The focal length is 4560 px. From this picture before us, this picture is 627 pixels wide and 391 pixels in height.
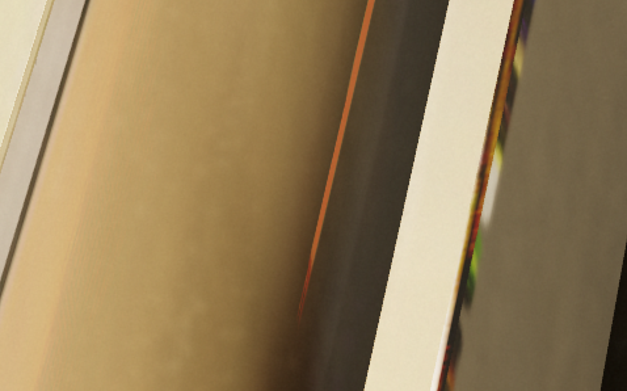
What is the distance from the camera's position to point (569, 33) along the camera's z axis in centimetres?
133.8

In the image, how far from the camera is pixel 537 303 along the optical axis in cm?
127.4

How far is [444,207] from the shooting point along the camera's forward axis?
4.565ft

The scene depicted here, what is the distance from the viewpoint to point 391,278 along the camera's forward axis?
137.0 centimetres

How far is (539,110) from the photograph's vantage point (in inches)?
51.12

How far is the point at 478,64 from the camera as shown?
4.723 ft

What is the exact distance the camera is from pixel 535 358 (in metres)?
1.267

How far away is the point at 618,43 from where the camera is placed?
1.390 metres

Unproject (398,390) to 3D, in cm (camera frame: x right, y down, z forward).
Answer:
(2.5, 5.7, 133.5)

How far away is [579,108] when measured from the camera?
1.339 metres
